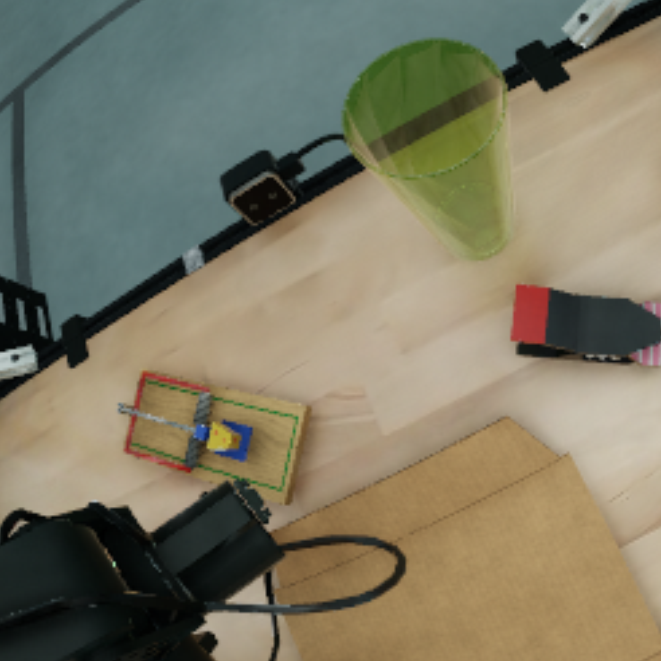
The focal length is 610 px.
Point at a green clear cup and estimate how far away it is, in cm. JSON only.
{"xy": [433, 157], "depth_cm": 40.6}
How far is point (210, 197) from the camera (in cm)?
160.6
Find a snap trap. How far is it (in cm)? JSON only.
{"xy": [170, 407], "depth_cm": 46.9}
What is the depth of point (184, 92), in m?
1.770
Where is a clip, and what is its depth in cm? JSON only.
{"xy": [597, 326], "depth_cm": 37.3}
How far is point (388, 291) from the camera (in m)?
0.451
